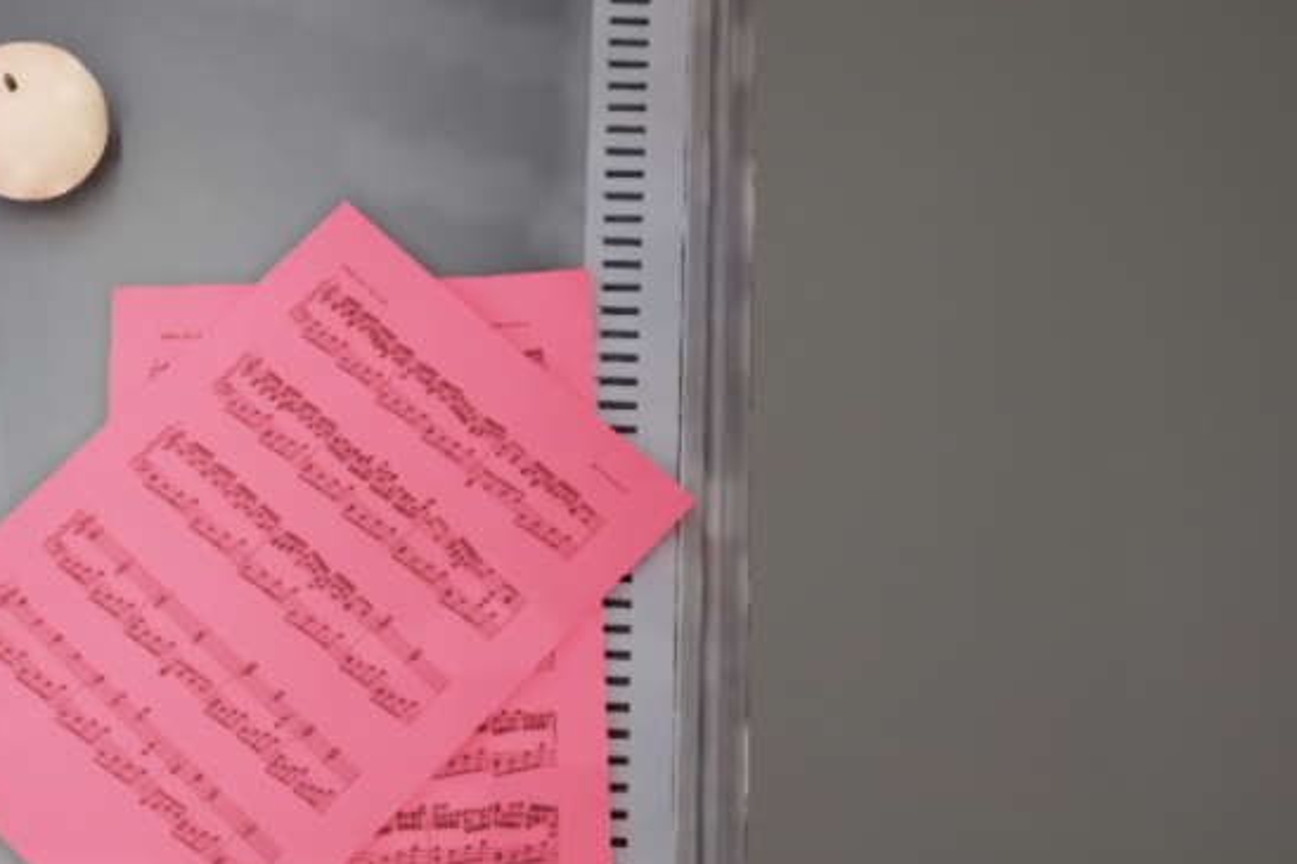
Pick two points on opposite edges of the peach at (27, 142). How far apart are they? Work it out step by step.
True size ~ 6.7 cm
Edges: (27, 43), (27, 198)
Size in pixels = 198 - 43 = 155 px
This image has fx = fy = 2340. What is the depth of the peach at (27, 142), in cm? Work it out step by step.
Distance = focal length * true size / size in pixels = 2340 * 6.7 / 155 = 101.1 cm
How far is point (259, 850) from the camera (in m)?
0.942
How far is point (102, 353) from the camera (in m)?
1.022
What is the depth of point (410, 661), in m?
0.967
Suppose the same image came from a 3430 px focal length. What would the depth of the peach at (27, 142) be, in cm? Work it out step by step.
Distance = focal length * true size / size in pixels = 3430 * 6.7 / 155 = 148.3 cm
